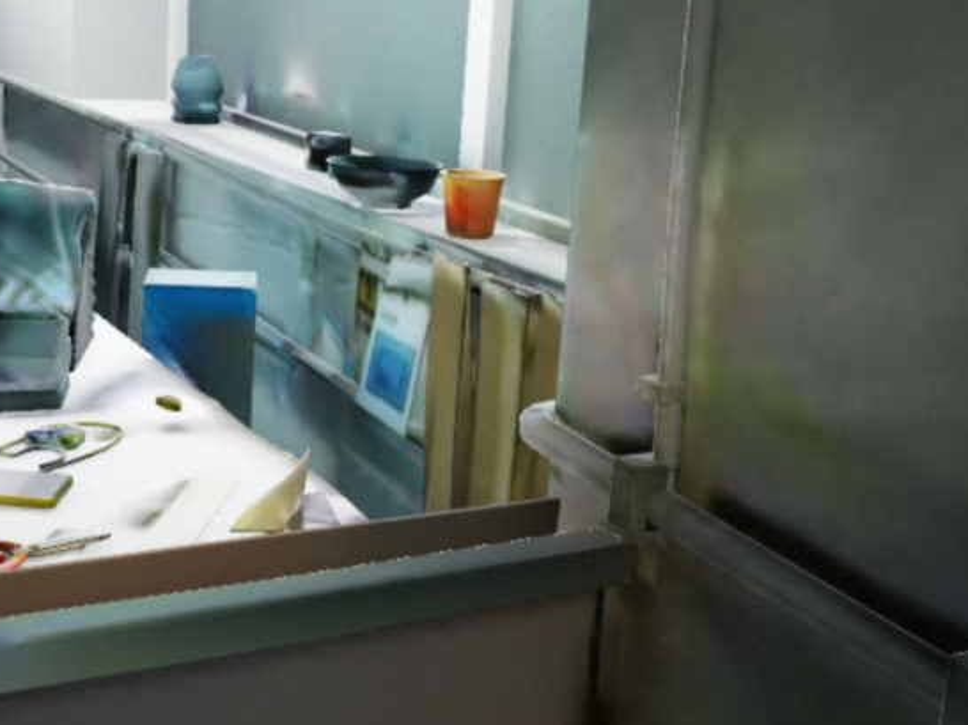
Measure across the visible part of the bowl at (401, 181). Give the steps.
Real size: about 12.1 cm
Opposite edges: (337, 180), (434, 184)
Apparent size = sqrt((434 - 337)^2 + (184 - 180)^2) = 97 px
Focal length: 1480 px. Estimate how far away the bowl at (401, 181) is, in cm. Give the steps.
Distance = focal length * real size / apparent size = 1480 * 12.1 / 97 = 184.6 cm
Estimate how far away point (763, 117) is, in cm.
87.9
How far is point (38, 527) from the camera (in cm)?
120.1
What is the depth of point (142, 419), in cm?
150.2
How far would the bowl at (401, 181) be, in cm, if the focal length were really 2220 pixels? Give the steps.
Distance = focal length * real size / apparent size = 2220 * 12.1 / 97 = 276.9 cm
